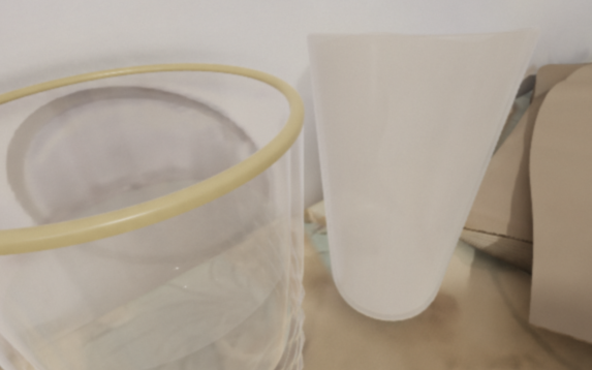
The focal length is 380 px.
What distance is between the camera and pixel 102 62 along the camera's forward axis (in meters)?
0.131

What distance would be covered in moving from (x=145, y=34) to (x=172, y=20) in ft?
0.037

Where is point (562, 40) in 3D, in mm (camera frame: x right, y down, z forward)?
(270, -146, 375)

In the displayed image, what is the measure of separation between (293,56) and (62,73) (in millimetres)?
95

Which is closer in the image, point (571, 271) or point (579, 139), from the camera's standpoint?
point (571, 271)

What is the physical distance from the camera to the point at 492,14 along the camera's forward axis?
0.895ft

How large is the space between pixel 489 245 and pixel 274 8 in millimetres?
146

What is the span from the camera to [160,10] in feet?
0.444

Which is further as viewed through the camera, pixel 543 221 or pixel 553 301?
pixel 543 221

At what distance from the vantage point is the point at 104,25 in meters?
0.127

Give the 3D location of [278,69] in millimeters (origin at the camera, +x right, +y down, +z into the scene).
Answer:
(-8, -54, 176)

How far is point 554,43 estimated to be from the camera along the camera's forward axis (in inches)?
14.39

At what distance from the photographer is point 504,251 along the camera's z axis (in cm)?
17.2

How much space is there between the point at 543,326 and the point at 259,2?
0.157 m

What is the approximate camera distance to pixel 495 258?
178mm

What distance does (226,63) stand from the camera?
0.159 m

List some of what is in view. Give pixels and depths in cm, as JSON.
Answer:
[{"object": "white plastic container", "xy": [416, 116], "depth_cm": 9.0}]

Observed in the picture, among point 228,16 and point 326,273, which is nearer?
point 228,16
